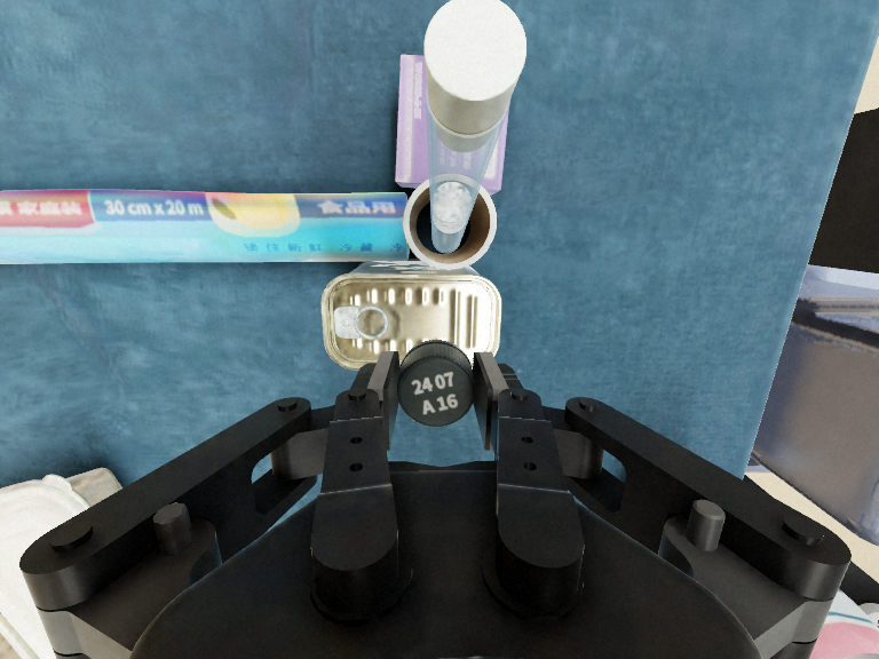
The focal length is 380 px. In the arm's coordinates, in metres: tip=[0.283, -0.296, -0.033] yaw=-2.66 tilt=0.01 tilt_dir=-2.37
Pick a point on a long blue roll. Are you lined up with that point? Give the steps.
Long blue roll: pixel (65, 229)
Spot straight below the gripper: (433, 331)
Offset right in the picture ≈ -0.225 m
Offset up in the picture ≈ 0.052 m
Picture right, in the arm's axes = (cos(yaw), sin(yaw)) = (cos(-2.66), sin(-2.66)) = (-0.886, -0.463)
Picture up, in the arm's axes = (-sin(yaw), cos(yaw)) = (0.463, -0.886)
Move = offset right × picture right + offset up × picture up = -0.225 × (-0.886, -0.463) + 0.052 × (0.463, -0.886) = (0.223, 0.058) m
Target = tip + move = (0.283, -0.296) + (0.223, 0.058) = (0.506, -0.238) m
Length of the move = √(0.223² + 0.058²) = 0.230 m
Lined up (within 0.02 m)? 0.230 ≥ 0.02, so no
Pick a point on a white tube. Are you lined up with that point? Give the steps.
White tube: pixel (483, 230)
Spot straight below the gripper: (433, 331)
Offset right in the picture ≈ 0.027 m
Offset up in the picture ≈ 0.055 m
Picture right, in the arm's axes = (cos(yaw), sin(yaw)) = (cos(-2.66), sin(-2.66)) = (-0.886, -0.463)
Picture up, in the arm's axes = (-sin(yaw), cos(yaw)) = (0.463, -0.886)
Move = offset right × picture right + offset up × picture up = 0.027 × (-0.886, -0.463) + 0.055 × (0.463, -0.886) = (0.002, -0.061) m
Target = tip + move = (0.283, -0.296) + (0.002, -0.061) = (0.285, -0.357) m
Length of the move = √(0.002² + (-0.061)²) = 0.061 m
Lined up (within 0.02 m)? 0.061 ≥ 0.02, so no
